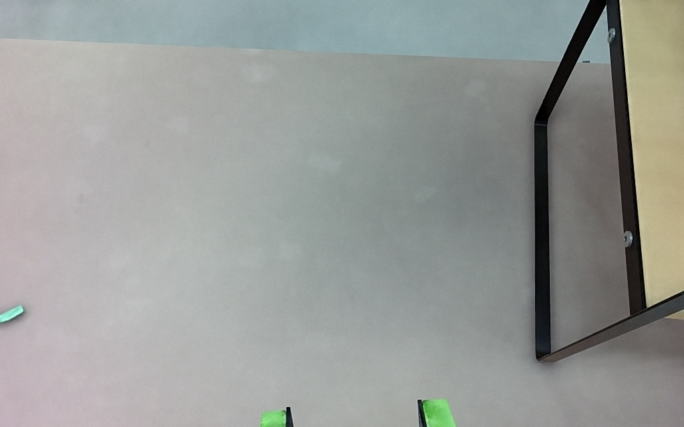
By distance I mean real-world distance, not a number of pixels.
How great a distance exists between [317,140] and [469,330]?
205 mm

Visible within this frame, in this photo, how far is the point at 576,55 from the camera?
14.83 inches

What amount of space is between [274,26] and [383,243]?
1.358m

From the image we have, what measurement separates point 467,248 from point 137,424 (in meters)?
0.283

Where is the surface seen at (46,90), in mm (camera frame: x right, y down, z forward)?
(-286, -119, 510)

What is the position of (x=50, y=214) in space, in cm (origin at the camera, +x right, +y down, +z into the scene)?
(-25.3, 0.1, 45.8)

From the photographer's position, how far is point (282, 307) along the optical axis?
0.413 meters

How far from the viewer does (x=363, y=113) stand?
475 millimetres

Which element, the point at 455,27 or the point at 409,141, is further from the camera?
the point at 455,27

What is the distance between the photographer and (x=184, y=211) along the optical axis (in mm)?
451

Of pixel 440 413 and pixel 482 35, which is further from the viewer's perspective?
pixel 482 35

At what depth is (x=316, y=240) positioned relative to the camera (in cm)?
43.2

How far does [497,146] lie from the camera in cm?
45.3

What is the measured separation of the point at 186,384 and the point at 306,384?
0.091 m

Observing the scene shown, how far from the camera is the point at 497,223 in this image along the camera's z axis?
1.400 ft

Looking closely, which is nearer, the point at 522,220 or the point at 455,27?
the point at 522,220

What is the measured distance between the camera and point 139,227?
44.8cm
